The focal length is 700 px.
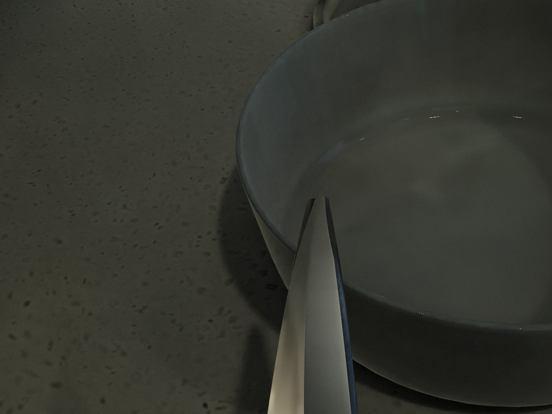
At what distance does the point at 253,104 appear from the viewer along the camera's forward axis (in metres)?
0.265

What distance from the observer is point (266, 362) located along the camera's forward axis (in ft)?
0.856

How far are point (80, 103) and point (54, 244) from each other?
10.8 centimetres

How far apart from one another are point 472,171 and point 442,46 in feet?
0.192

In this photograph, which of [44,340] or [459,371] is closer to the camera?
[459,371]

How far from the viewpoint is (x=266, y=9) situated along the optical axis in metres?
0.444

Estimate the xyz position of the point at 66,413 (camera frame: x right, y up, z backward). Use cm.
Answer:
(-7.7, -7.5, -25.6)

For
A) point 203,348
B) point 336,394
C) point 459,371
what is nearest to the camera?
point 336,394

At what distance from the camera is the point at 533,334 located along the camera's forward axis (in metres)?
0.180

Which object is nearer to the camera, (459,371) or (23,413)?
(459,371)

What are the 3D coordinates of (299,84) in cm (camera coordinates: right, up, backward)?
(1.0, 5.1, -29.4)

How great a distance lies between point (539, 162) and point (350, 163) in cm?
8.3

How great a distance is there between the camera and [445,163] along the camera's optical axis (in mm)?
313

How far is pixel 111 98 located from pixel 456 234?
0.213m

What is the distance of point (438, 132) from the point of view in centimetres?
32.8

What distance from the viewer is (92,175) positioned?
13.78 inches

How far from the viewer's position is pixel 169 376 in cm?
26.2
